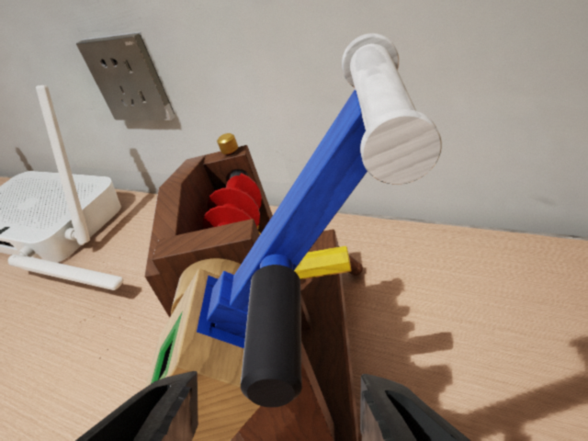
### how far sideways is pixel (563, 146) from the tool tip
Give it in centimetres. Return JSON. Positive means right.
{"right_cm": 18.6}

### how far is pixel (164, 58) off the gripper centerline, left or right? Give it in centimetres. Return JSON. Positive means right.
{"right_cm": -11.7}

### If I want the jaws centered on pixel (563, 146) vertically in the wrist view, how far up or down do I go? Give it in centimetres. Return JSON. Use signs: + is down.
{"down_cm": -5.7}

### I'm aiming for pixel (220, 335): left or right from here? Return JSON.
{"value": "left"}

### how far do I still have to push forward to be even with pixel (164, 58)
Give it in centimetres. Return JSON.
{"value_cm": 38.5}

